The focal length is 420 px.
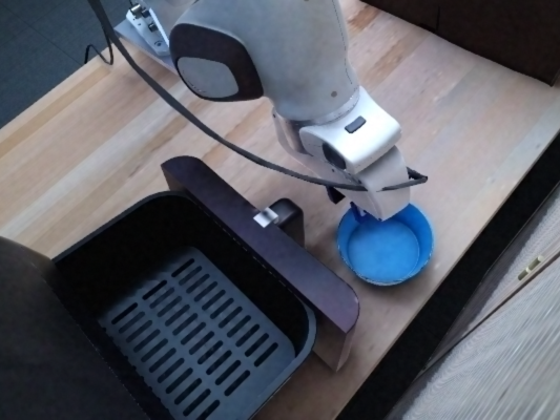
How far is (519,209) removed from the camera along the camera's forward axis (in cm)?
135.6

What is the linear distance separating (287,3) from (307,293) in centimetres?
25.5

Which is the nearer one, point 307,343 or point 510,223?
point 307,343

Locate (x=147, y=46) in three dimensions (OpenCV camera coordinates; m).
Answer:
(-0.251, -0.310, 0.810)

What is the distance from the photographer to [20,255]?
38.7 centimetres

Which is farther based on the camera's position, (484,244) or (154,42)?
(484,244)

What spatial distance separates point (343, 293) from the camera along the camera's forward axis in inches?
16.10

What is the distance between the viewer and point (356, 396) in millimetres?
1191

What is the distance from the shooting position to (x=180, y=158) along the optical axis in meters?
0.52

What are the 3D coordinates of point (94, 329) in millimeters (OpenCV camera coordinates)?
(-164, 106, 379)

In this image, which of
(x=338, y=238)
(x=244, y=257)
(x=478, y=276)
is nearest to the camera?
(x=244, y=257)

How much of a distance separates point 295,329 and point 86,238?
0.833 feet

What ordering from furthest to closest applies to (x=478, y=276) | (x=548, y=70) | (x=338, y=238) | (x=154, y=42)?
(x=478, y=276) > (x=154, y=42) > (x=548, y=70) > (x=338, y=238)

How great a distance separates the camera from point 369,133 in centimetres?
38.4

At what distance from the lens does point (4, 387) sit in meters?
0.25

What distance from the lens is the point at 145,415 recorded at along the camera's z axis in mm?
314

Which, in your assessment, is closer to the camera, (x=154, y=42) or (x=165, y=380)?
(x=165, y=380)

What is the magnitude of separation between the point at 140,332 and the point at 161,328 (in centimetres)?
3.6

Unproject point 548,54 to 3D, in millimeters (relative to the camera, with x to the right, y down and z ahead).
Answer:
(392, -227, 600)

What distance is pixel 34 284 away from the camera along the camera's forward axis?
14.21 inches

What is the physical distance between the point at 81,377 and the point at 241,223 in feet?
0.71

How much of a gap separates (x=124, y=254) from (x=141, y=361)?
0.13m

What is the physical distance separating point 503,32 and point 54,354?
2.282 ft
